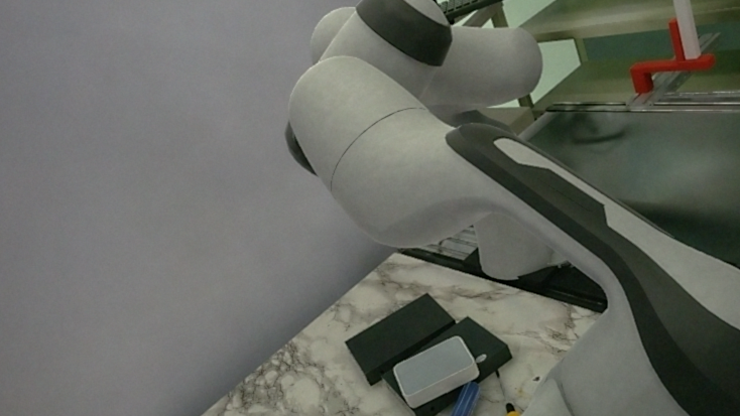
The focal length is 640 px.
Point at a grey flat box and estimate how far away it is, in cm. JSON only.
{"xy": [448, 359], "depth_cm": 87.0}
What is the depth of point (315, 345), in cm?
110.4
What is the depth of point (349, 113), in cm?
51.4
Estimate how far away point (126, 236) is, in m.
1.001
